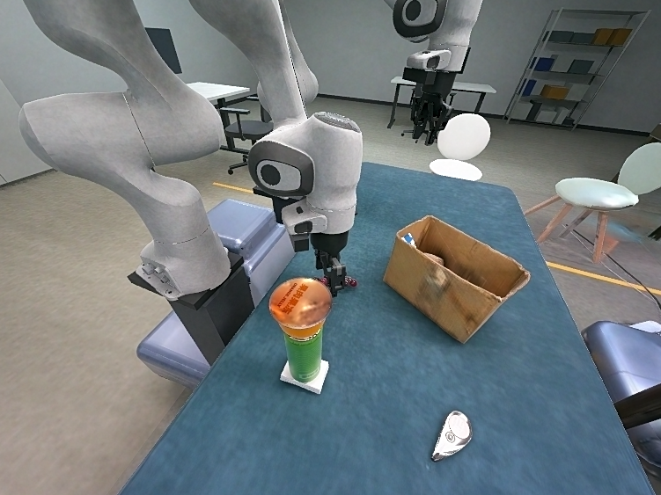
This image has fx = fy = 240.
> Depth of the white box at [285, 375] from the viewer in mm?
431 mm
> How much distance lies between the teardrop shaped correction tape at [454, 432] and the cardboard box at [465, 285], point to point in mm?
238 mm
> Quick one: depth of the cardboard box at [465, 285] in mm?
446 mm
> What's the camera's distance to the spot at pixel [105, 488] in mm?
867 mm
